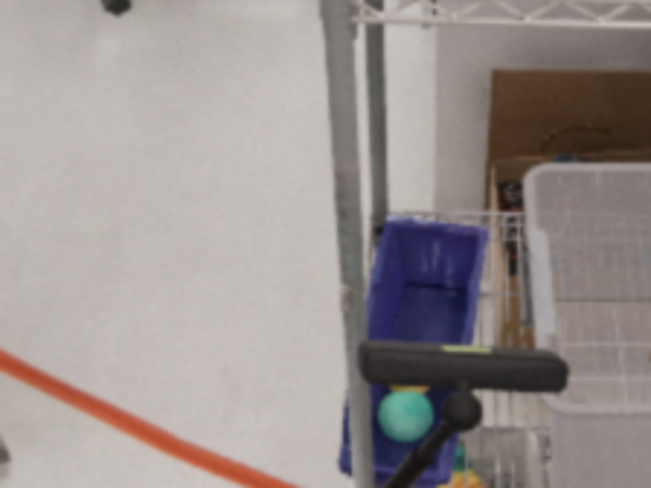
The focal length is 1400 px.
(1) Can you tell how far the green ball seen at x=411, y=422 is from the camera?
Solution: About 1.76 meters from the camera.
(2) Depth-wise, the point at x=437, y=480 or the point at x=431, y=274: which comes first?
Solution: I'd say the point at x=437, y=480.
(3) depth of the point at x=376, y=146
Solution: It's about 1.94 meters away.
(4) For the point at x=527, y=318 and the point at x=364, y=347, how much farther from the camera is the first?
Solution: About 0.49 meters further away.
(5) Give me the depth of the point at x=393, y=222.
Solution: Around 1.90 meters.
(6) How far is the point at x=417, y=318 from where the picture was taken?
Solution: The point at x=417, y=318 sits about 1.94 meters away.
